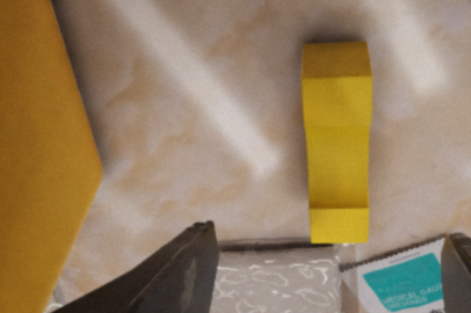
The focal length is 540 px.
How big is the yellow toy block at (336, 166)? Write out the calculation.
Actual span ~ 8.0 cm
Edge pixels: (336, 42), (336, 243)
Span in pixels = 243 - 42 = 201 px
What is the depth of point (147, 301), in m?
0.099
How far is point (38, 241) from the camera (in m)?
0.175
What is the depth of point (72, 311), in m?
0.092
